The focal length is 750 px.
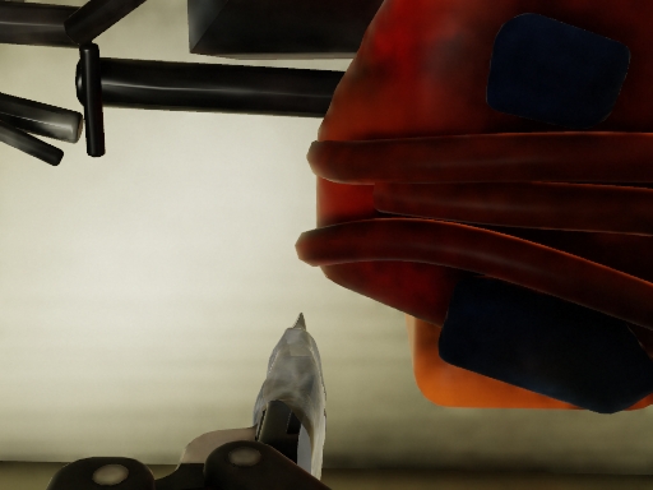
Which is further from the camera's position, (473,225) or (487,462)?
(487,462)

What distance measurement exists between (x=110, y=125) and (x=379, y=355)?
0.118 m

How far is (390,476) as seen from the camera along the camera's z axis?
0.858ft

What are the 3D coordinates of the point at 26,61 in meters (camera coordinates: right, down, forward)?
(-0.097, -0.059, 0.242)

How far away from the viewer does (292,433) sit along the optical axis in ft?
0.393

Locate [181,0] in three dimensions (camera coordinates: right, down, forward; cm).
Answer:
(-4.5, -7.7, 23.5)

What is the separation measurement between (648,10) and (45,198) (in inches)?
8.08

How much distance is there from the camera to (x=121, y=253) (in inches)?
10.01

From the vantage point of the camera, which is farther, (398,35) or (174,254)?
(174,254)

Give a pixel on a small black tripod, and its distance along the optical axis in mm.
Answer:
[281,98], 152 mm

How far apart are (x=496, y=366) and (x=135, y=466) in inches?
2.50

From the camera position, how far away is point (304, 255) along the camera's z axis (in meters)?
0.129

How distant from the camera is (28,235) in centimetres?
25.5

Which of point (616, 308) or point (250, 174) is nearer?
point (616, 308)

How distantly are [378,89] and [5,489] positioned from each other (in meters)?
0.213

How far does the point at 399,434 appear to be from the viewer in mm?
263

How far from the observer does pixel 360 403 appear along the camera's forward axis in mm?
261

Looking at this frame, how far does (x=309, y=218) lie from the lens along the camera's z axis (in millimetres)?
248
